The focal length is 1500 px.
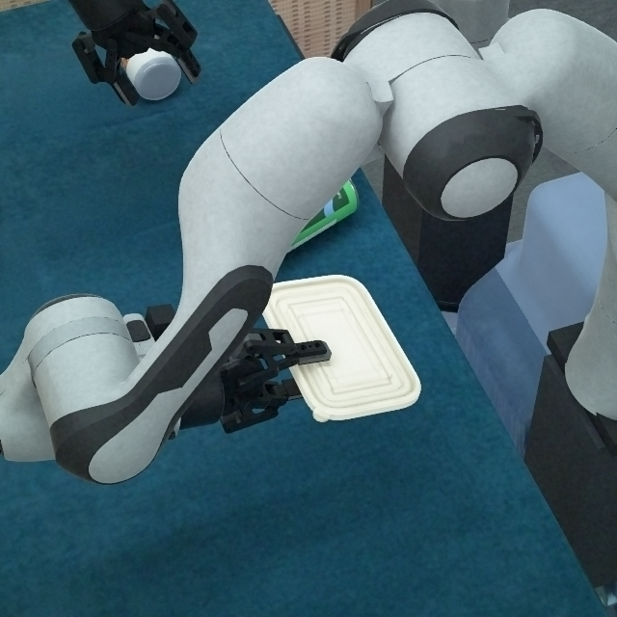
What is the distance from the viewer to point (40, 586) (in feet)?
5.14

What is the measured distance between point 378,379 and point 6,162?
0.70 m

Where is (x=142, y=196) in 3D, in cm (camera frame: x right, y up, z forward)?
(-21.4, 14.5, 192.8)

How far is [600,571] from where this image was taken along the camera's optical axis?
192.7 centimetres

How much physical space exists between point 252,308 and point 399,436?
0.48 m

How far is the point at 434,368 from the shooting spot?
175.0 centimetres

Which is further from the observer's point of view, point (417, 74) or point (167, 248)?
point (167, 248)

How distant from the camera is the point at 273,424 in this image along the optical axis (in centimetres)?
169.9

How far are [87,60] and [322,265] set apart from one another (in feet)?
1.24

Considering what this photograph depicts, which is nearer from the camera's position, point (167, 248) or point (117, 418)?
point (117, 418)

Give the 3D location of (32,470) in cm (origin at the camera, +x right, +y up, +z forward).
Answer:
(-30.6, -18.0, 165.9)

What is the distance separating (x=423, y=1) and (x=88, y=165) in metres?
0.78

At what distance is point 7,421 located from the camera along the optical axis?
4.503 ft

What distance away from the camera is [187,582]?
1570 mm

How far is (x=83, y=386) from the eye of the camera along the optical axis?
129.6cm

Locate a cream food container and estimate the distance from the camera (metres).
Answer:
[346,379], 1.514 metres

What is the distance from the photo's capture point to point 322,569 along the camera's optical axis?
1.58m
